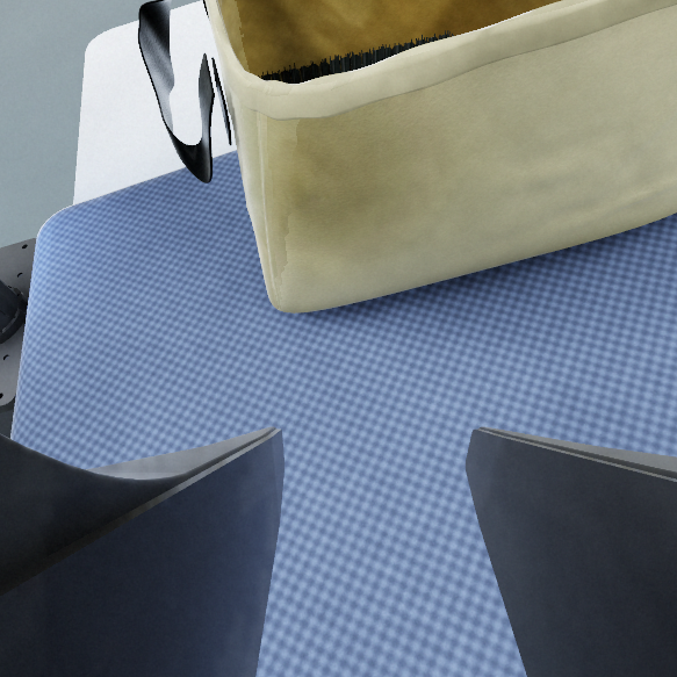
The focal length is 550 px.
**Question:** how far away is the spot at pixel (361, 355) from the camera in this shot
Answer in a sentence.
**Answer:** In this image, the depth of the spot at pixel (361, 355) is roughly 29.7 cm.

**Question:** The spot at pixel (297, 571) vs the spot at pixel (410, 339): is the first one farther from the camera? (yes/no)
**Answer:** No.

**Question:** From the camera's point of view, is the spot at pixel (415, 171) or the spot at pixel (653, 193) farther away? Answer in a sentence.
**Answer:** Depth comparison of the spot at pixel (653, 193) and the spot at pixel (415, 171): the farther is the spot at pixel (653, 193).

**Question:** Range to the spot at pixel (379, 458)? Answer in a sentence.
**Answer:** The z-distance from the camera to the spot at pixel (379, 458) is 26.4 cm.

